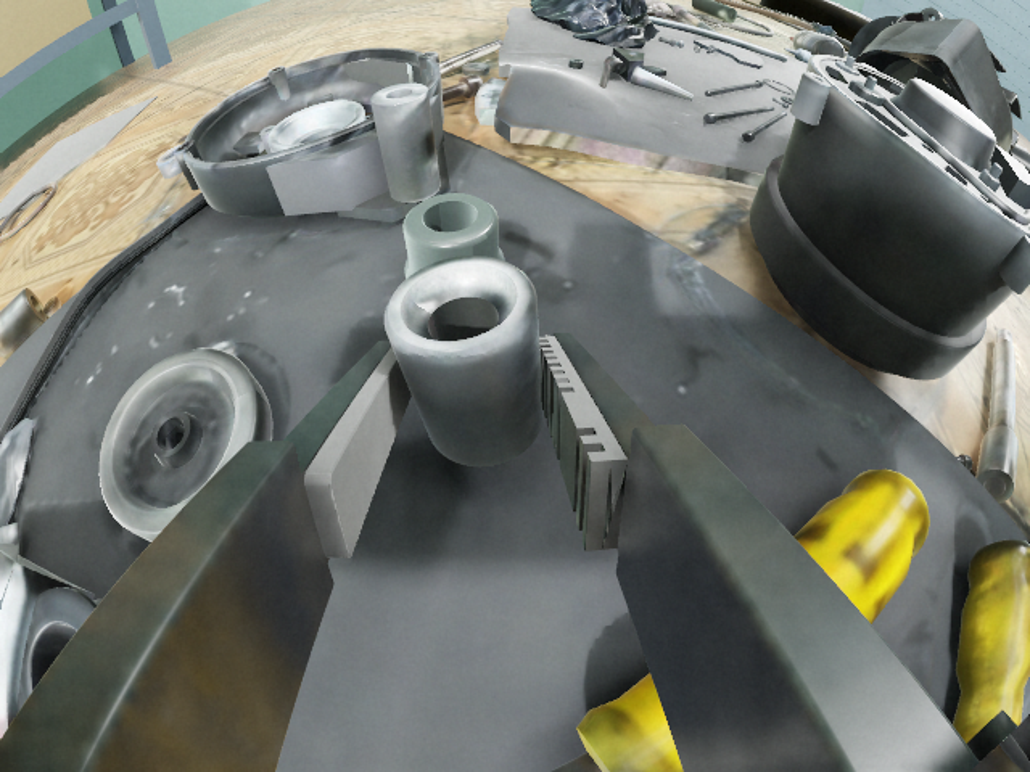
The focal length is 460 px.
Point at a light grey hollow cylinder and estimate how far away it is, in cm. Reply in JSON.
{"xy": [444, 346], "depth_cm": 7.0}
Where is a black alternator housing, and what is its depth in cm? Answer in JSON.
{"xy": [894, 205], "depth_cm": 9.9}
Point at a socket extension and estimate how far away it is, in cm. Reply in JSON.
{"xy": [1000, 449], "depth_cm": 11.4}
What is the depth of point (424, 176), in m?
0.162
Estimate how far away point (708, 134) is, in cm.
24.2
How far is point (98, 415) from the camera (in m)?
0.122
